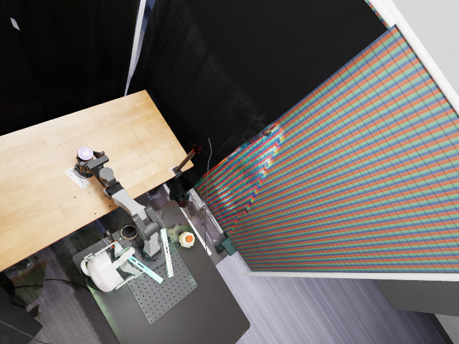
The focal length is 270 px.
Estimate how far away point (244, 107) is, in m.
1.385
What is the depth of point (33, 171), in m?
1.351
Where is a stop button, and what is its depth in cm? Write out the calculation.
Location: (189, 237)
Opposite edges: (177, 237), (194, 242)
Span in pixels = sqrt((194 - 177)^2 + (242 - 237)^2) = 18 px
Physical span: about 10.6 cm
Depth = focal length * physical span / span in pixels = 270 * 10.6 / 18 = 159.0 cm
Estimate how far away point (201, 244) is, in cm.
162.9
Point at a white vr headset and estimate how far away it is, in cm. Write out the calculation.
Location: (110, 279)
Opposite edges: (104, 248), (124, 283)
Span in pixels = sqrt((124 - 104)^2 + (283 - 248)^2) = 40 px
Physical span: about 18.7 cm
Depth = focal length * physical span / span in pixels = 270 * 18.7 / 40 = 126.2 cm
